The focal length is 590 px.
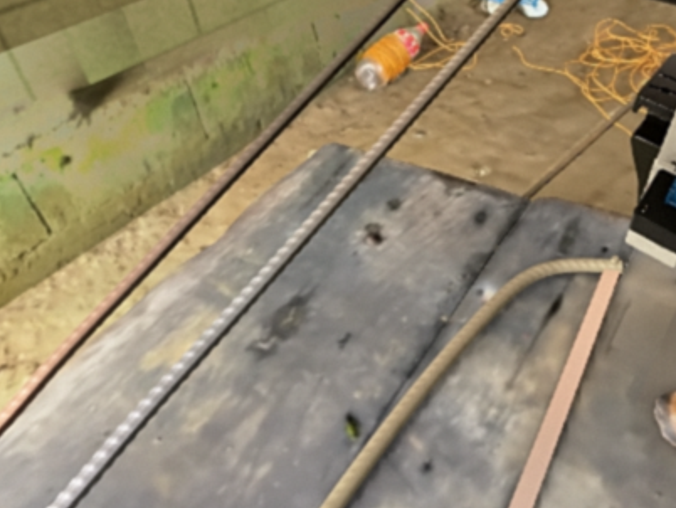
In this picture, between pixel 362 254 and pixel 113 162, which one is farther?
pixel 113 162

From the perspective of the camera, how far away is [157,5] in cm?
133.2

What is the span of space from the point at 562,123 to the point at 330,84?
2.343ft

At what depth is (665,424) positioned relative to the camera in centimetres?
38.8

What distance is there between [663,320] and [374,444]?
244mm

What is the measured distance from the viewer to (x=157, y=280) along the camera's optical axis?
1.416 m

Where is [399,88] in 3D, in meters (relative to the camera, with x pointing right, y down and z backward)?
(0.191, -0.509, -1.747)

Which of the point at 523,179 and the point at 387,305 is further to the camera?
the point at 523,179

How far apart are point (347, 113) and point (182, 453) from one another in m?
1.388

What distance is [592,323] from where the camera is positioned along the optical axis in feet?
1.496

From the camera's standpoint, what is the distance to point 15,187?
130.7 centimetres

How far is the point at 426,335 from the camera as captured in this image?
491 mm

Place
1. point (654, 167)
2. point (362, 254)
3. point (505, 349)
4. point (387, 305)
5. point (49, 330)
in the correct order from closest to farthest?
point (654, 167) → point (505, 349) → point (387, 305) → point (362, 254) → point (49, 330)

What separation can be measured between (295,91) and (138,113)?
476 millimetres

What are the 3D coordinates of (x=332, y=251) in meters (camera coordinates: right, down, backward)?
(-0.003, -0.006, -0.581)

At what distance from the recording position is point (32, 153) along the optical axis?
129.9cm

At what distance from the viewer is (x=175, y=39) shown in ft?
4.585
